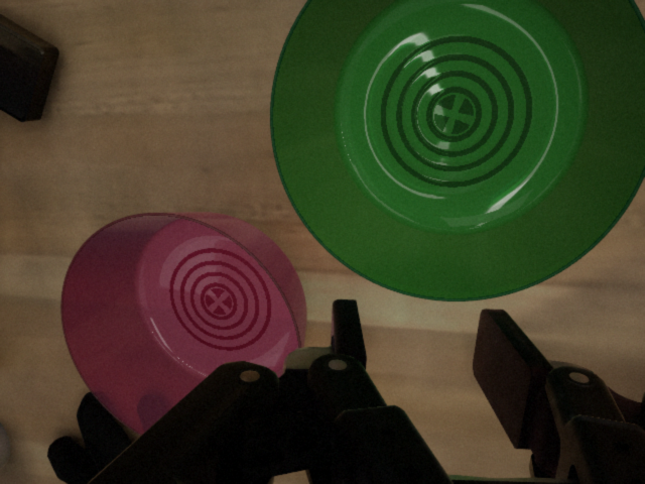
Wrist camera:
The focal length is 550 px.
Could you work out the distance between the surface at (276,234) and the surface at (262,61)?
82 mm
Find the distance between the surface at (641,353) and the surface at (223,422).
219 mm
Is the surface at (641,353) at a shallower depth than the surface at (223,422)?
no
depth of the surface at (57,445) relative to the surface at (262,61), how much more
90 mm
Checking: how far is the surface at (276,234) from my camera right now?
275 mm
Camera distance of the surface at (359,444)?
87 mm
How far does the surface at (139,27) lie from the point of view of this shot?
262 mm
